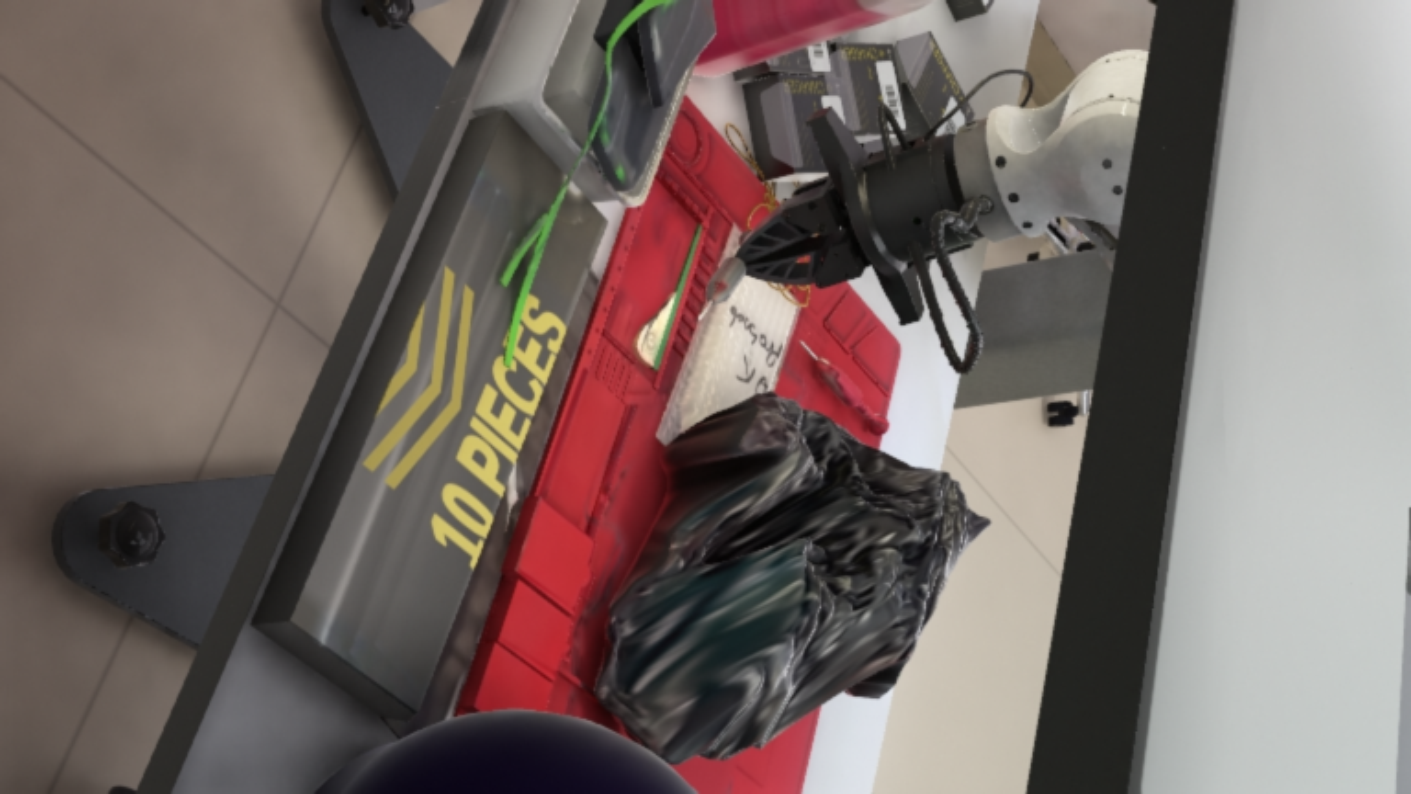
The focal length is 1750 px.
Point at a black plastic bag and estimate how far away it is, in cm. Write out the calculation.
Location: (787, 524)
Opposite edges: (643, 540), (905, 663)
Size in pixels = sqrt((905 - 643)^2 + (663 - 540)^2) = 289 px
Real size ≈ 18.4 cm
Distance = focal length * real size / size in pixels = 1750 * 18.4 / 289 = 111.4 cm
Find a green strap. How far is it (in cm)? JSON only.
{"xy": [548, 217], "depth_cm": 102.8}
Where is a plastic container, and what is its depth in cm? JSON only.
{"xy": [522, 63], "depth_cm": 105.0}
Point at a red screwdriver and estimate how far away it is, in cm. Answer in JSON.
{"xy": [842, 385], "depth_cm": 131.8}
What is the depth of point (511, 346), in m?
1.012
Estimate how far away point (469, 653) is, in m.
0.996
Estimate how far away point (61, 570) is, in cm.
173.7
